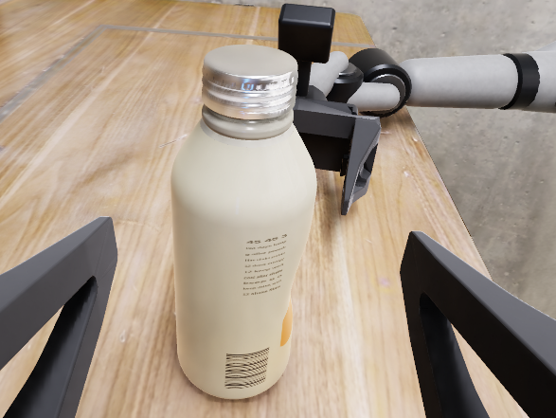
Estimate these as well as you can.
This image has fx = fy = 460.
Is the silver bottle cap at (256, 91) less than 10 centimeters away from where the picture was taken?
no
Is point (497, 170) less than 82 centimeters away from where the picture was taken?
no
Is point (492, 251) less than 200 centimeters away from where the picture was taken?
yes
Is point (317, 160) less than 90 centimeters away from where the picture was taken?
yes
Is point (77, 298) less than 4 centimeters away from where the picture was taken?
no
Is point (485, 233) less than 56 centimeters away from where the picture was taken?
no
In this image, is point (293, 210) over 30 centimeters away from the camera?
no
